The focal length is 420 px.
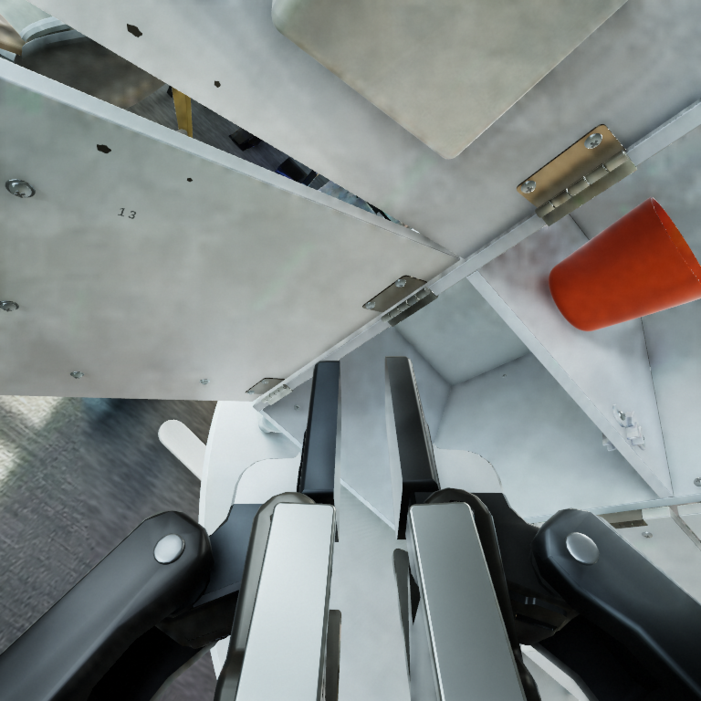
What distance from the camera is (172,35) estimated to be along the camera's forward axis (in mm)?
154

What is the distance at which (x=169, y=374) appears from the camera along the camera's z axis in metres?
0.356

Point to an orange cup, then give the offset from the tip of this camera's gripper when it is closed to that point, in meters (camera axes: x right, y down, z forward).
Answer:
(624,267), offset (0.180, -0.065, 0.169)

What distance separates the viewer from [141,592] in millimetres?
60

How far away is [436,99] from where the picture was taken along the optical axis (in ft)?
0.482

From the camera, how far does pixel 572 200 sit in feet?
0.719

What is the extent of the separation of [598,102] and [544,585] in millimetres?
201

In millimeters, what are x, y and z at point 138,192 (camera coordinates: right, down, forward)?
(-88, -65, 174)

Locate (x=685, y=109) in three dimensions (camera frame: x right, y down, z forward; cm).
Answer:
(14.7, -10.5, 18.4)

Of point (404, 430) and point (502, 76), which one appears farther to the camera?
point (502, 76)

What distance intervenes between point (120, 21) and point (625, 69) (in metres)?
0.195

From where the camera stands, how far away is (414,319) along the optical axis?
2.131 ft

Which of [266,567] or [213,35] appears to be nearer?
[266,567]

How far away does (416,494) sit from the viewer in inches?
3.01

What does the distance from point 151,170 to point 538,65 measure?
0.145m

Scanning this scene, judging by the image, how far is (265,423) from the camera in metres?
0.510

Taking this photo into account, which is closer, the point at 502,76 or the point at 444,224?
the point at 502,76
